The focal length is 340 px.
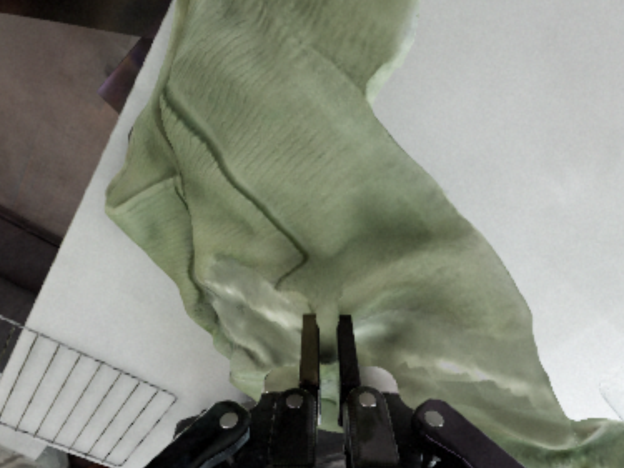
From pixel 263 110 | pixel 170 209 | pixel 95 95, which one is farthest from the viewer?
pixel 95 95

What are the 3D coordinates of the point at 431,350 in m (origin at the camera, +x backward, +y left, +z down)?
(-0.134, -0.049, 0.048)

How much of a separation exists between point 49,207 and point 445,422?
54.42 inches

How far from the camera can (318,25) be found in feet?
0.453

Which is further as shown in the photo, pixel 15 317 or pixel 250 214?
pixel 15 317

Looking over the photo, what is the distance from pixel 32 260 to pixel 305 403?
1.250 m

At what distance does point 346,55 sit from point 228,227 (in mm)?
113

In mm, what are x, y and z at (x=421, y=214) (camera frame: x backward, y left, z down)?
(-145, -48, -8)

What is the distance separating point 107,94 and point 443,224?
977 mm

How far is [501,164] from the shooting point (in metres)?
0.276

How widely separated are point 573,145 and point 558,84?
5.2 cm

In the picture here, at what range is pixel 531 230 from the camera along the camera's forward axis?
30.2 cm

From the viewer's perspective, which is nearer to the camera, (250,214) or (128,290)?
(250,214)

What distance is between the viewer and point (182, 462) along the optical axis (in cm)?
8.2

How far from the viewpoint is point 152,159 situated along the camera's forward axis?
0.238m

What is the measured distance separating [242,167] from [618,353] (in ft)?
1.519

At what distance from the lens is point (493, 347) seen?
0.119 metres

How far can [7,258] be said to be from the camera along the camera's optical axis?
3.221 feet

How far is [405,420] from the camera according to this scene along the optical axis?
0.317ft

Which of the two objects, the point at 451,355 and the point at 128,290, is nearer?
the point at 451,355

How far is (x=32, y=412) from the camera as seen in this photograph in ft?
1.433

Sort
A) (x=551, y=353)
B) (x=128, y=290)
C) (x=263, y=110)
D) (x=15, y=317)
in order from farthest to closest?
1. (x=15, y=317)
2. (x=551, y=353)
3. (x=128, y=290)
4. (x=263, y=110)

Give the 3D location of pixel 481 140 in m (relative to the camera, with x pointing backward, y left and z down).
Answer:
(-0.268, -0.137, -0.074)
